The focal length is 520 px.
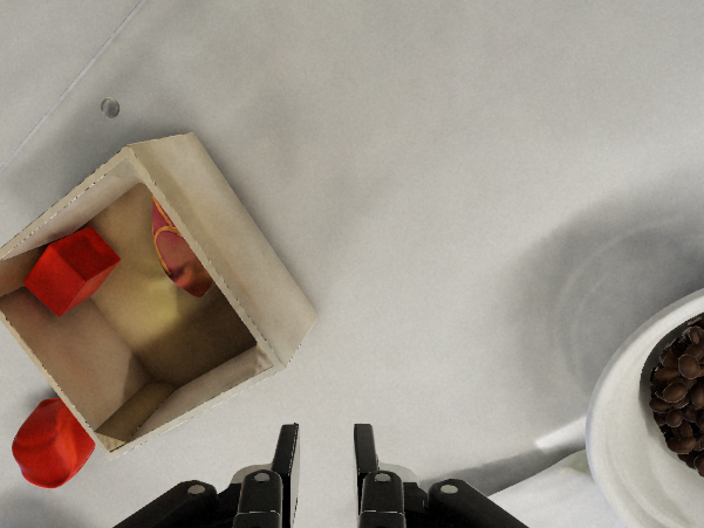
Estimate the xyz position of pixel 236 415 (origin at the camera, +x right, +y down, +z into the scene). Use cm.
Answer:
(-7.8, 10.1, 35.4)

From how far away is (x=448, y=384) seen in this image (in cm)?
31.4

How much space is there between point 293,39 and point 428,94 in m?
0.077

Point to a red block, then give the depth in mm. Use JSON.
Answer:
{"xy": [57, 286], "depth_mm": 300}

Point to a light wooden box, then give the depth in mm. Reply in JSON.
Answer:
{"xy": [103, 367], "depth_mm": 327}

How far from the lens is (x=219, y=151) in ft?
0.985

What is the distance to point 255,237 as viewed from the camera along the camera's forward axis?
0.300 m

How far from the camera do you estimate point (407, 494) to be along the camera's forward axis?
6.28 inches

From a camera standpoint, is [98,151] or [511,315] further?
[98,151]

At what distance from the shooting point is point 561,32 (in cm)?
24.7

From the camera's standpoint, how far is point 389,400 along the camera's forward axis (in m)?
0.326

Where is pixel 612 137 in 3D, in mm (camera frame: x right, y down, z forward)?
(127, -62, 257)

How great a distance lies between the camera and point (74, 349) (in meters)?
0.315

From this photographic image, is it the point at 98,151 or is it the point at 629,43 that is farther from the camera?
the point at 98,151

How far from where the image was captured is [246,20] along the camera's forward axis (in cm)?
27.5

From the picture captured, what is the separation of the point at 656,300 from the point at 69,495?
17.04 inches

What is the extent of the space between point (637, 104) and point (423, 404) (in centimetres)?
19.9

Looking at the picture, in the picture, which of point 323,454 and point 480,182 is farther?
point 323,454

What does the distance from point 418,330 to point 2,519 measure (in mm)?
392
